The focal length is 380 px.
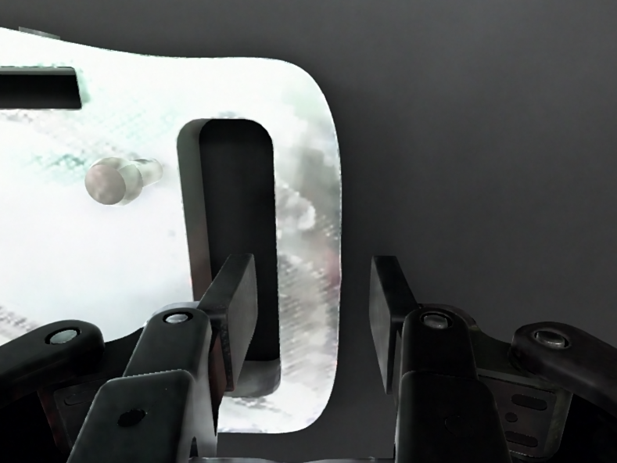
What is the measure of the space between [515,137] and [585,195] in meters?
0.035

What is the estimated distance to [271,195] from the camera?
13.9cm

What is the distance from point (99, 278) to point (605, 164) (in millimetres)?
175

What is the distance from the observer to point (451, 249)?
142 millimetres

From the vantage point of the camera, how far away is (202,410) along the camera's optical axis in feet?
0.190

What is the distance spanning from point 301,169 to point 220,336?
54mm

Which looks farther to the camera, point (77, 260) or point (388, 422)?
point (388, 422)

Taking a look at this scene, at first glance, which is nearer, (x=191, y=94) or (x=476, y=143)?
(x=191, y=94)

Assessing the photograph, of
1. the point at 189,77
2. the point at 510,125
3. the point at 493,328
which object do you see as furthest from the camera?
the point at 493,328

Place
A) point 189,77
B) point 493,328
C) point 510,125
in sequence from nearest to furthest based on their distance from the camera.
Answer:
point 189,77 < point 510,125 < point 493,328

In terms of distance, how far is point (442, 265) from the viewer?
14.4 cm

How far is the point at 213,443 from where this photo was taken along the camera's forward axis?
6.8 centimetres

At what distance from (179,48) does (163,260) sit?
68 millimetres

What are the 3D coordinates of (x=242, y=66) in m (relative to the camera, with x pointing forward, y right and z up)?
(0.106, -0.018, 0.044)

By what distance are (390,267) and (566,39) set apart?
0.305 ft

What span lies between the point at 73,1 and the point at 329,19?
7.9cm

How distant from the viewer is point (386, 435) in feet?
0.554

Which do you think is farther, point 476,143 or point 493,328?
point 493,328

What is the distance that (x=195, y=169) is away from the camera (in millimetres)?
130

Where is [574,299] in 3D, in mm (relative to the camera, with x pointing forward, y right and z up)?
(146, 104, -27)

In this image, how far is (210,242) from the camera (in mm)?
145

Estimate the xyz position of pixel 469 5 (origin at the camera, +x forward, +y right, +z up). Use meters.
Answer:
(0.119, 0.050, 0.069)

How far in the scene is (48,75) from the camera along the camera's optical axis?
0.425 ft
